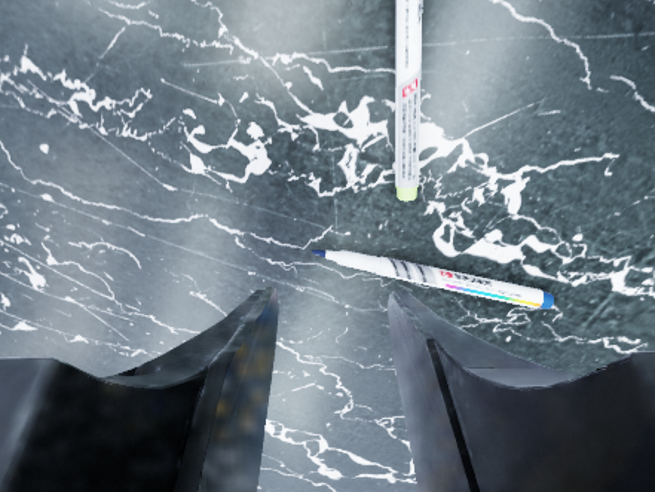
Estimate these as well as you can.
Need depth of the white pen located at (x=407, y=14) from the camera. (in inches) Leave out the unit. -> 6.6
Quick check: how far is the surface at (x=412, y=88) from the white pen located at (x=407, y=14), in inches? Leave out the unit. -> 1.1
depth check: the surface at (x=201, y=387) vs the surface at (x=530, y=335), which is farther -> surface at (x=530, y=335)
